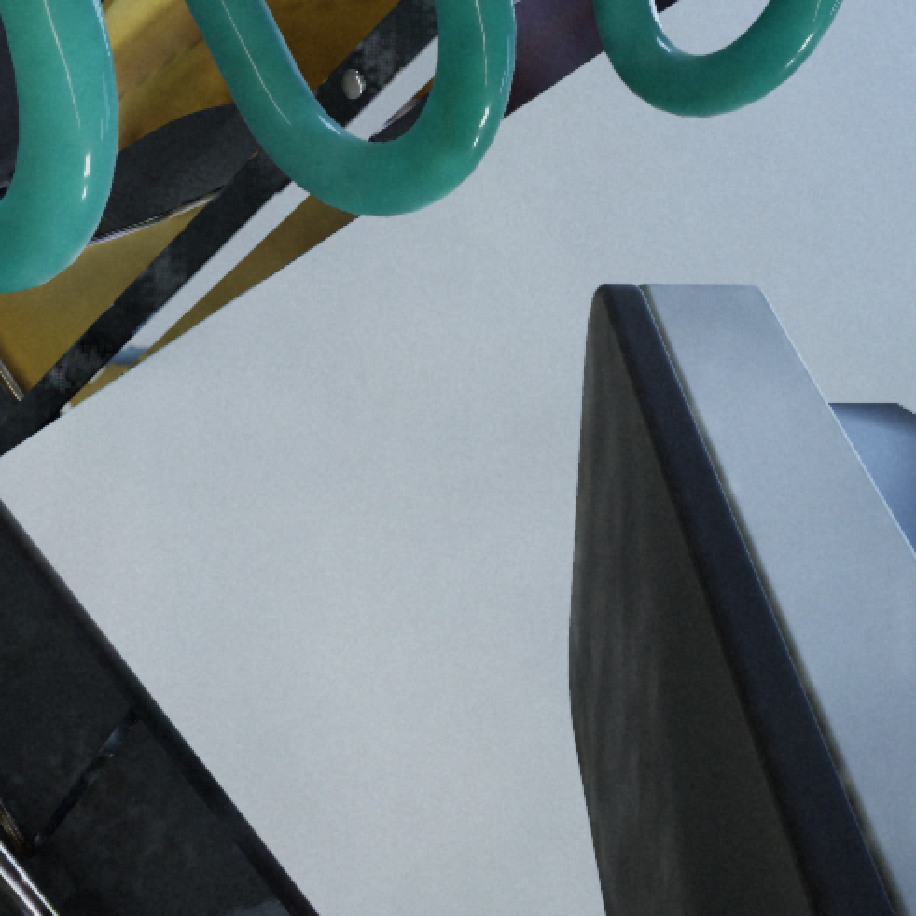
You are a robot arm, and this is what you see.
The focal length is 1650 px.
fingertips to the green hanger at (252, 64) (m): 0.136
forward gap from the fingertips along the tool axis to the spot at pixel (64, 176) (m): 0.072
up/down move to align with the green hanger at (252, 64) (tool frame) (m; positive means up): -0.024
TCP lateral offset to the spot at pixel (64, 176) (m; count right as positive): -0.017
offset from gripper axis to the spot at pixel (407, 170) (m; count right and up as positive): 0.013, -0.029
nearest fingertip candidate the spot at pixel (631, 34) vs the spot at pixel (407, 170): spot at pixel (407, 170)
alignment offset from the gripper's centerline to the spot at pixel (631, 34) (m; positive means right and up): 0.047, -0.032
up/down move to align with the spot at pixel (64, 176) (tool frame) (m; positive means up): -0.014
